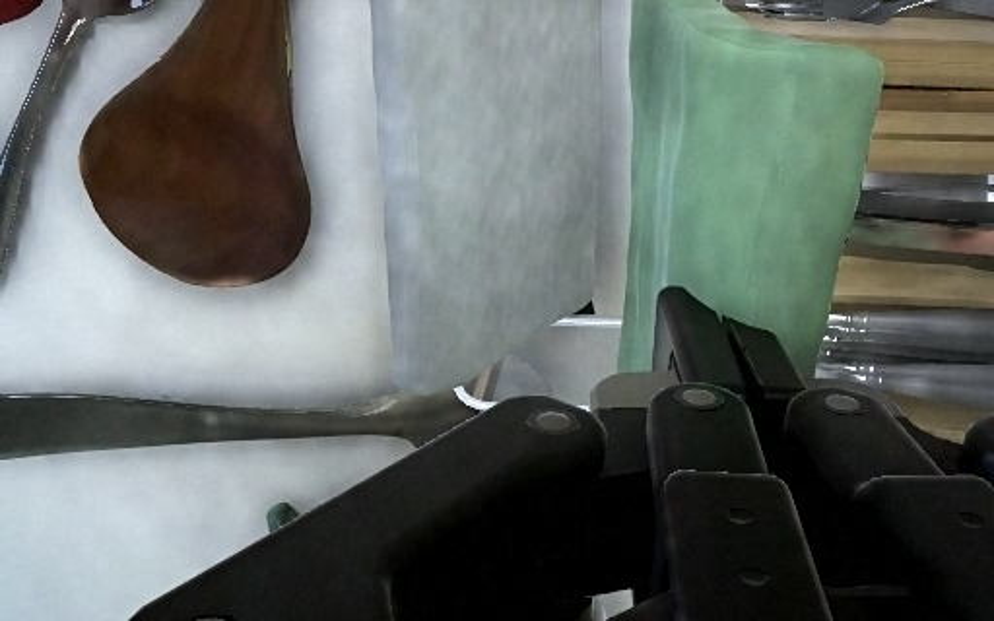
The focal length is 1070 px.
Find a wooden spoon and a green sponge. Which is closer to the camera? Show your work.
Wooden spoon: pixel (181, 191), depth ≈ 31.5 cm
Green sponge: pixel (771, 136), depth ≈ 14.3 cm
Depths: 14.3 < 31.5
Closer: green sponge
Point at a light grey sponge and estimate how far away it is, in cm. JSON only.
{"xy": [445, 99], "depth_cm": 23.6}
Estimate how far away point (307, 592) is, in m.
0.091
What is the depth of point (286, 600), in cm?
9.0
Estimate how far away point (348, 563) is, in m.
0.095
